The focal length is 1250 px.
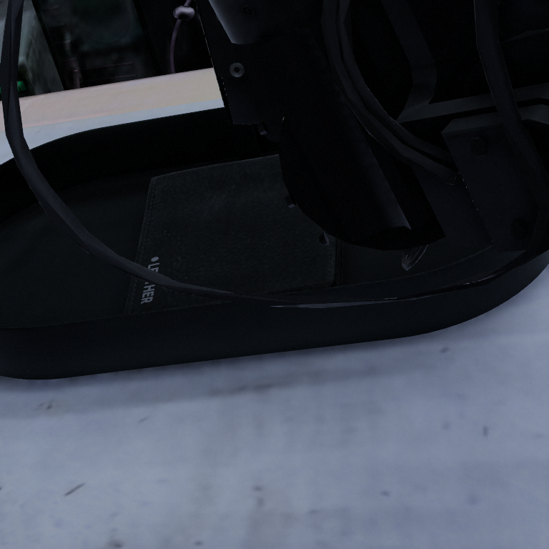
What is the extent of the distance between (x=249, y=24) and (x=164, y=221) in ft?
0.93

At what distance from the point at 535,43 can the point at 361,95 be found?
4.2cm

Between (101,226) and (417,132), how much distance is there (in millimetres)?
357

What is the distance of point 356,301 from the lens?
0.916 ft

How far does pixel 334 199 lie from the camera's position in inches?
12.79

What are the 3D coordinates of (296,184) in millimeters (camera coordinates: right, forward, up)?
(6, 328, 24)

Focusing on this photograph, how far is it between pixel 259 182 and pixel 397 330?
4.78 inches

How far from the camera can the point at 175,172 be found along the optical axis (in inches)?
24.10

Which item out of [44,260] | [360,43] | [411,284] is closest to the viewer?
[360,43]

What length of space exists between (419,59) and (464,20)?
1.7cm

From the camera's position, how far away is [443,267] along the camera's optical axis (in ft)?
1.61

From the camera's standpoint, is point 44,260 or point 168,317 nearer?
point 168,317

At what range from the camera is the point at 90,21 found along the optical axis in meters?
1.81

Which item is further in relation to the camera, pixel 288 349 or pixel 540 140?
pixel 288 349

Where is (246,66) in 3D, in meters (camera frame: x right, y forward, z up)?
(-0.009, 0.422, 0.070)

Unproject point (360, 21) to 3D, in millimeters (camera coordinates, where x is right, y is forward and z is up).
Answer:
(21, 302, 61)

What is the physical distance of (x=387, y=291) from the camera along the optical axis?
0.49m

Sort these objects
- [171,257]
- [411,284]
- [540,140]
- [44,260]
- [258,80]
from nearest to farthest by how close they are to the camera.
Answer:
[540,140] < [258,80] < [411,284] < [171,257] < [44,260]

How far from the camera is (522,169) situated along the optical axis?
0.26 meters

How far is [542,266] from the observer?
0.52m

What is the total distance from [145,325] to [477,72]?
269 mm

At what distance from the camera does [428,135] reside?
28.0cm
